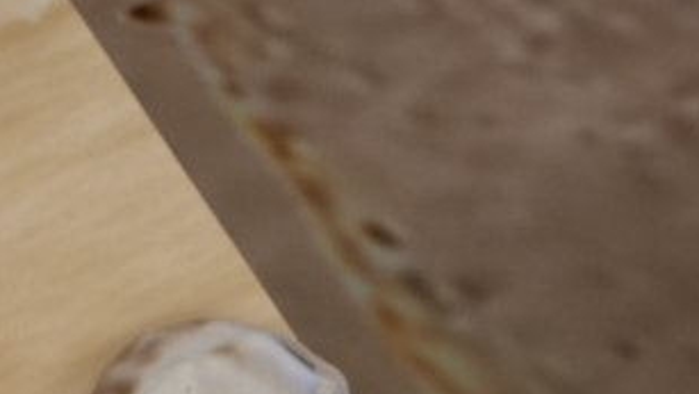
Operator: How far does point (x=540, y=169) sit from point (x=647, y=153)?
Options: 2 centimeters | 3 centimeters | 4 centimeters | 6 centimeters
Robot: 6 centimeters
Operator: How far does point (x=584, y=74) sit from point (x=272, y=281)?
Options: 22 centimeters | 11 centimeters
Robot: 22 centimeters
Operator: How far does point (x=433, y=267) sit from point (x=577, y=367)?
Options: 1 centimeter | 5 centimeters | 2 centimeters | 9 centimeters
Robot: 9 centimeters
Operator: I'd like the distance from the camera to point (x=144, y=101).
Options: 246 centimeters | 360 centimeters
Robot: 246 centimeters
